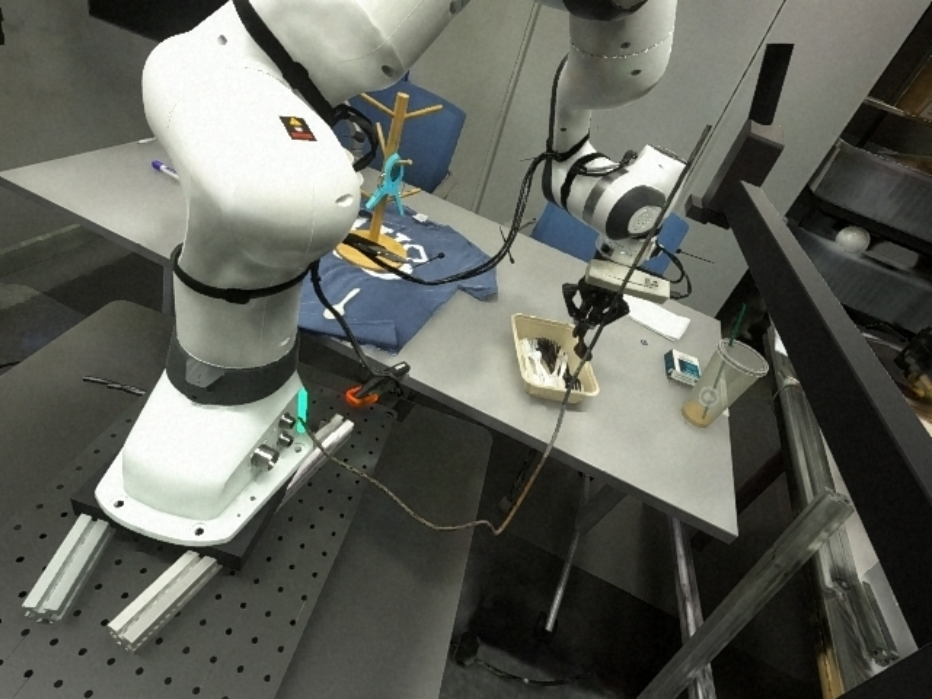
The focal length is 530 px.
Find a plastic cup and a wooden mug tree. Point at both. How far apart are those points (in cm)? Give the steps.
Plastic cup: at (708, 405), depth ≈ 101.5 cm
Wooden mug tree: at (396, 115), depth ≈ 101.4 cm
Difference in the image plane ≈ 81.7 cm
Depth difference = 101.5 − 101.4 = 0.1 cm
Straight-line distance = √(difference in the image plane² + depth difference²) = √(81.7² + 0.1²) = 81.7 cm
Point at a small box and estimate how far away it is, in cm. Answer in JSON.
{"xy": [677, 367], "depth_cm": 116.8}
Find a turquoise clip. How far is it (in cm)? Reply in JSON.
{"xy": [389, 185], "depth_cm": 107.2}
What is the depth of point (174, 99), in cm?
37.4
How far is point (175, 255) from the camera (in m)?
0.441
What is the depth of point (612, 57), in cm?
55.2
